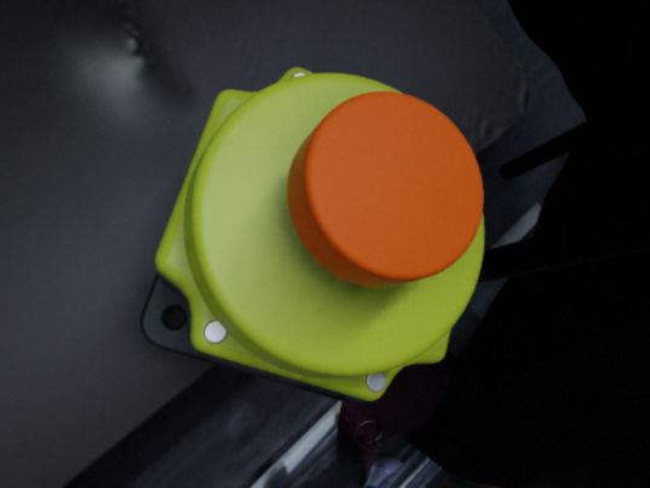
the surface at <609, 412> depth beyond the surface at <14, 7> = 0.481 m
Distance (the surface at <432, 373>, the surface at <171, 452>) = 0.497 m
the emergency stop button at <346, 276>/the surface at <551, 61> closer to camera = the emergency stop button at <346, 276>
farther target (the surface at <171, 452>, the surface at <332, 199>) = the surface at <171, 452>
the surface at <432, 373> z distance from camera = 1.014 m
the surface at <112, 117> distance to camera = 0.182 m
